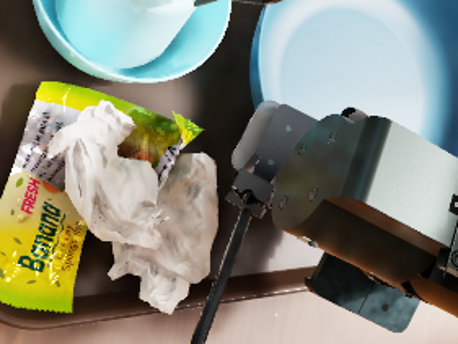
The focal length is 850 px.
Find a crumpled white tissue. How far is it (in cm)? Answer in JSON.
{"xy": [93, 158], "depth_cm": 47.0}
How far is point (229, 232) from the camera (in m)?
0.545
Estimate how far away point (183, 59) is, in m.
0.520
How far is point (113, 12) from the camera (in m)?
0.459
